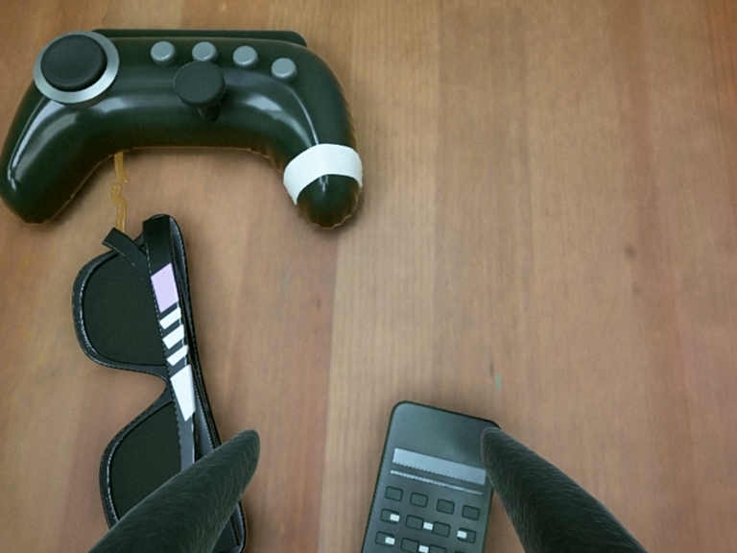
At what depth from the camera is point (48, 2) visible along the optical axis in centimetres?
32.4

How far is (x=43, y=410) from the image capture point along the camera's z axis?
259 mm

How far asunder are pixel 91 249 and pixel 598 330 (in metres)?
0.228

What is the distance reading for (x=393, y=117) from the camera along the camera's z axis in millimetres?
301

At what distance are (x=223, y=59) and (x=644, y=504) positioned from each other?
0.837 feet

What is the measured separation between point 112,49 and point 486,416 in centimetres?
22.6

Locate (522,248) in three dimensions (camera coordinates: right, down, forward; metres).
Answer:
(0.069, -0.013, 0.280)

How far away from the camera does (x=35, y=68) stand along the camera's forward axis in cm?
27.0

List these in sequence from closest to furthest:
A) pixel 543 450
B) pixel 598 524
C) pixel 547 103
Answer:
pixel 598 524 < pixel 543 450 < pixel 547 103

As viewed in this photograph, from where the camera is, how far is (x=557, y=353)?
0.265 metres

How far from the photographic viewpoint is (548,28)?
0.317 m

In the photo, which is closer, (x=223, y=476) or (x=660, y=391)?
(x=223, y=476)

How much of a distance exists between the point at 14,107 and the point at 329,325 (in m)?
0.191

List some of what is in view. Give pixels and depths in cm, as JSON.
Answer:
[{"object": "black sunglasses", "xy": [132, 300], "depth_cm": 26.9}, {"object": "black game controller", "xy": [93, 106], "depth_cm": 27.0}]

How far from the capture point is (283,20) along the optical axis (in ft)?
1.047

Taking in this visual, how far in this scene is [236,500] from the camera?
0.536ft

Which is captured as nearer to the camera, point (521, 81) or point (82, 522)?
point (82, 522)

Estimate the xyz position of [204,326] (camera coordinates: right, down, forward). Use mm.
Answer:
(-71, 22, 270)
